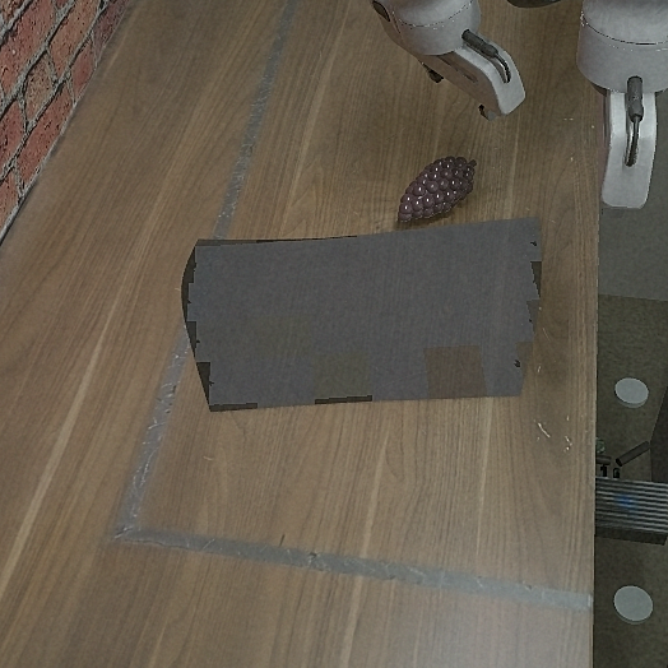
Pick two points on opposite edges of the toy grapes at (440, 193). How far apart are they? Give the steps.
Actual size ≈ 5.9 cm
Edges: (420, 173), (453, 206)
Apparent size = √((453 − 420)² + (206 − 173)²) = 47 px
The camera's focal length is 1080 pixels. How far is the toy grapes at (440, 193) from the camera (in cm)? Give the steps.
Distance from the camera = focal length × actual size / apparent size = 1080 × 5.9 / 47 = 135.6 cm
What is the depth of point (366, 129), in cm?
149.5
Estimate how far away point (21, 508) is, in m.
1.11
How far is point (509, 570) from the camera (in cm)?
103.5
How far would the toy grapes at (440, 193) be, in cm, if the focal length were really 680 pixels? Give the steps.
Distance from the camera = focal length × actual size / apparent size = 680 × 5.9 / 47 = 85.4 cm
